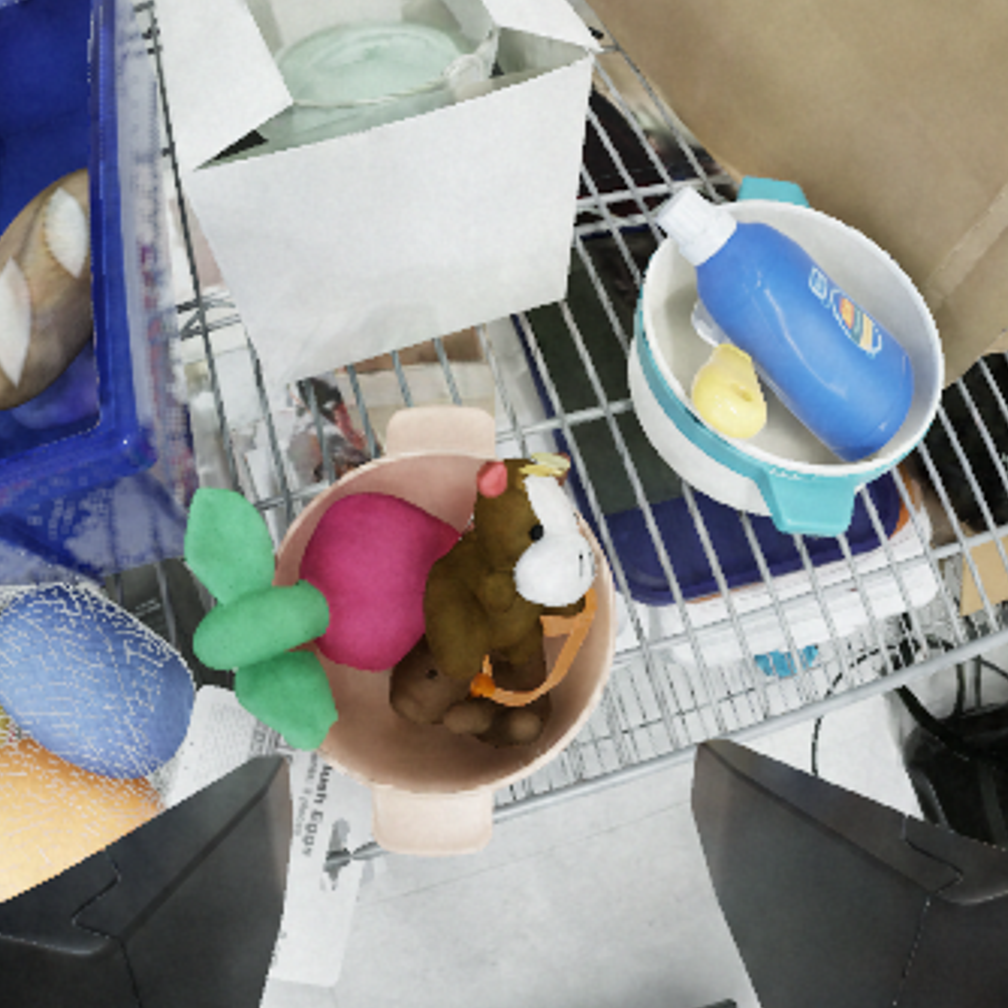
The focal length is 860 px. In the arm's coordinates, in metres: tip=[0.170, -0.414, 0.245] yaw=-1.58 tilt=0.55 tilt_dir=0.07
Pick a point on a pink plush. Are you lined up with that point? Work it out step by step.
Pink plush: at (360, 586)
Where the gripper would land: (486, 806)
Gap right in the image ≈ -0.039 m
Gap up in the image ≈ 0.073 m
Image right, in the arm's axes = (cos(yaw), sin(yaw)) = (cos(-1.58), sin(-1.58)) = (-0.009, -1.000)
Image up, in the arm's axes = (-sin(yaw), cos(yaw)) = (1.000, -0.009)
Move = gap right × image right + gap up × image up = -0.039 × (-0.009, -1.000) + 0.073 × (1.000, -0.009) = (0.073, 0.038) m
New position = tip + move = (0.170, -0.414) + (0.073, 0.038) = (0.243, -0.376) m
Length of the move = √(0.073² + 0.038²) = 0.082 m
Lined up (within 0.02 m)? 0.082 ≥ 0.02, so no
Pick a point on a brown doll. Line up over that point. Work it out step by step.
Brown doll: at (514, 499)
Where the gripper would land: (486, 806)
Gap right in the image ≈ 0.011 m
Gap up in the image ≈ 0.091 m
Image right, in the arm's axes = (cos(yaw), sin(yaw)) = (cos(-1.58), sin(-1.58)) = (-0.009, -1.000)
Image up, in the arm's axes = (-sin(yaw), cos(yaw)) = (1.000, -0.009)
Move = gap right × image right + gap up × image up = 0.011 × (-0.009, -1.000) + 0.091 × (1.000, -0.009) = (0.091, -0.012) m
New position = tip + move = (0.170, -0.414) + (0.091, -0.012) = (0.261, -0.426) m
Length of the move = √(0.091² + (-0.012)²) = 0.092 m
Lined up before the move (within 0.02 m)? 0.092 ≥ 0.02, so no
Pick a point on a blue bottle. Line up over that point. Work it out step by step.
Blue bottle: at (780, 282)
Where the gripper would land: (486, 806)
Gap right in the image ≈ 0.115 m
Gap up in the image ≈ 0.177 m
Image right, in the arm's axes = (cos(yaw), sin(yaw)) = (cos(-1.58), sin(-1.58)) = (-0.009, -1.000)
Image up, in the arm's axes = (-sin(yaw), cos(yaw)) = (1.000, -0.009)
Move = gap right × image right + gap up × image up = 0.115 × (-0.009, -1.000) + 0.177 × (1.000, -0.009) = (0.176, -0.117) m
New position = tip + move = (0.170, -0.414) + (0.176, -0.117) = (0.346, -0.531) m
Length of the move = √(0.176² + (-0.117)²) = 0.211 m
Lined up before the move (within 0.02 m)? 0.211 ≥ 0.02, so no
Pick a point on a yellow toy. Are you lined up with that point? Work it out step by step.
Yellow toy: at (725, 408)
Where the gripper would land: (486, 806)
Gap right in the image ≈ 0.084 m
Gap up in the image ≈ 0.123 m
Image right, in the arm's axes = (cos(yaw), sin(yaw)) = (cos(-1.58), sin(-1.58)) = (-0.009, -1.000)
Image up, in the arm's axes = (-sin(yaw), cos(yaw)) = (1.000, -0.009)
Move = gap right × image right + gap up × image up = 0.084 × (-0.009, -1.000) + 0.123 × (1.000, -0.009) = (0.122, -0.085) m
New position = tip + move = (0.170, -0.414) + (0.122, -0.085) = (0.292, -0.499) m
Length of the move = √(0.122² + (-0.085)²) = 0.149 m
Lined up (within 0.02 m)? 0.149 ≥ 0.02, so no
